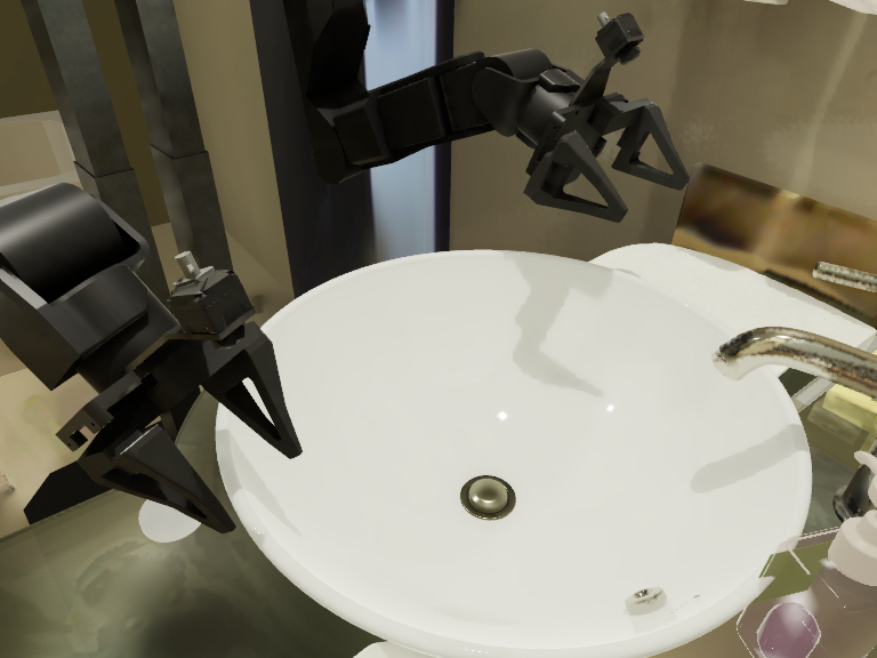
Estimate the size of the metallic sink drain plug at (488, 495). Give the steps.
True span: about 3.4 cm
Opposite edges: (469, 495), (506, 495)
Span in the image = 506 - 469 = 37 px
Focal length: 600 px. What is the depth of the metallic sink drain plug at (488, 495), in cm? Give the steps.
Distance = focal length * true span / span in the image = 600 * 3.4 / 37 = 55.1 cm
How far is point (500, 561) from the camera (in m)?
0.497
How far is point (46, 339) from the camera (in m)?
0.297
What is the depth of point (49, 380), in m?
0.323
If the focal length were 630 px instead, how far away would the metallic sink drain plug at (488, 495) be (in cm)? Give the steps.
Distance = focal length * true span / span in the image = 630 * 3.4 / 37 = 57.9 cm
